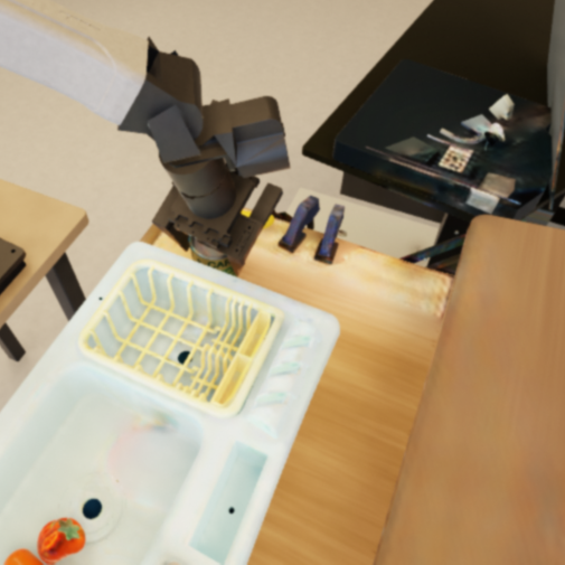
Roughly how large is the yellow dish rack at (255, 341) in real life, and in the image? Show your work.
True size: about 18.3 cm
Edges: (105, 298), (260, 369)
Size in the image = sqrt((260 - 105)^2 + (369 - 298)^2) = 170 px
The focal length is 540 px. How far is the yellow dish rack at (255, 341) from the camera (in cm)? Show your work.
Depth = focal length * true size / size in the image = 540 * 18.3 / 170 = 58.1 cm
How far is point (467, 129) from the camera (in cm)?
93.0
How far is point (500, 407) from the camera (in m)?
0.473
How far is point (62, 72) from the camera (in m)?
0.425
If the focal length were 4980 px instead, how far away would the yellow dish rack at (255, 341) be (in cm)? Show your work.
Depth = focal length * true size / size in the image = 4980 * 18.3 / 170 = 536.1 cm
